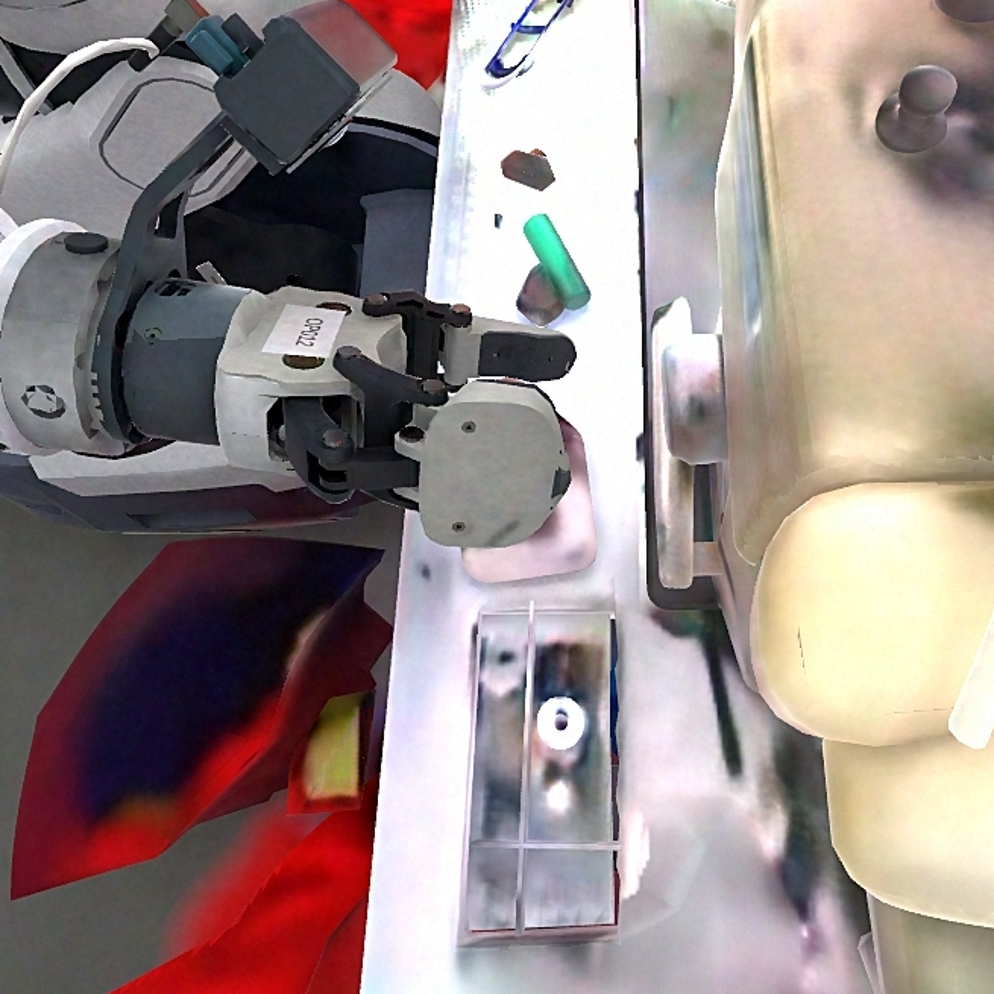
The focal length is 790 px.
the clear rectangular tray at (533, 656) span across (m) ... 0.061
